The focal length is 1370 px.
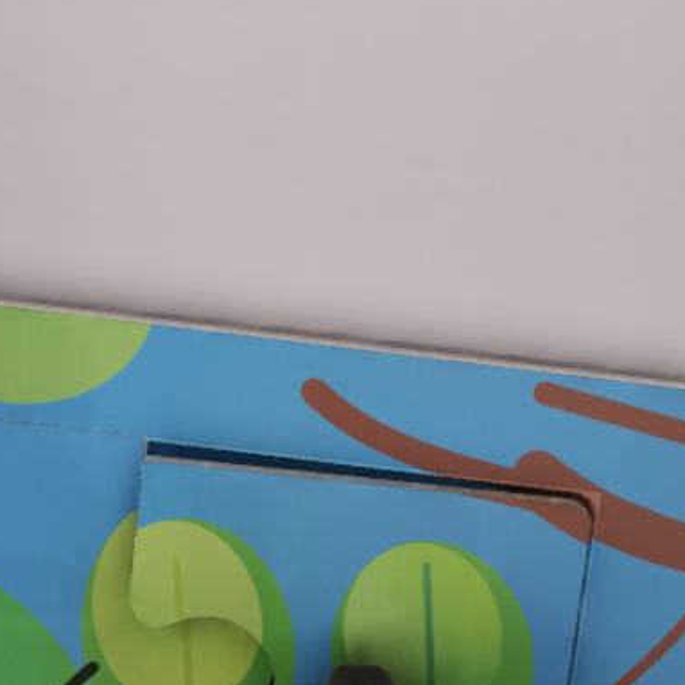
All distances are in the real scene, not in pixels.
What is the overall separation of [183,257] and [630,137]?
0.142ft

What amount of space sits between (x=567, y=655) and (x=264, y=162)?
0.054 metres

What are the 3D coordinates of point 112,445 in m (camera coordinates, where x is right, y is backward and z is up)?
(-0.021, -0.126, -0.009)

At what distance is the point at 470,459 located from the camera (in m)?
0.126

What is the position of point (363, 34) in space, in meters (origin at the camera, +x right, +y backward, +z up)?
(0.002, -0.126, 0.028)

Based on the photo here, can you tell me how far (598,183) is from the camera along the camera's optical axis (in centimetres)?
12.8

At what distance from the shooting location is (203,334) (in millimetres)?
125

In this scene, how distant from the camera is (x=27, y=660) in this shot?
0.128 metres

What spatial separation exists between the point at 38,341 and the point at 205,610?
2.9cm

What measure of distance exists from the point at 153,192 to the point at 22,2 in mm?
21

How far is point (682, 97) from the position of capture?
12.7cm

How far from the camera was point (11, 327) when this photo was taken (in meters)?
0.124

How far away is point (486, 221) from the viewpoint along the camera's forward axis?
12.9cm

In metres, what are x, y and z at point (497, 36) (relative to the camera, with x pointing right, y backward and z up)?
(0.014, -0.127, 0.028)

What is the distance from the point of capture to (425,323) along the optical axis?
0.426 ft

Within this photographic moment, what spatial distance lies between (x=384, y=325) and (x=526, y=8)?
0.105 feet

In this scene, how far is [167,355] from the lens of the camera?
4.91 inches
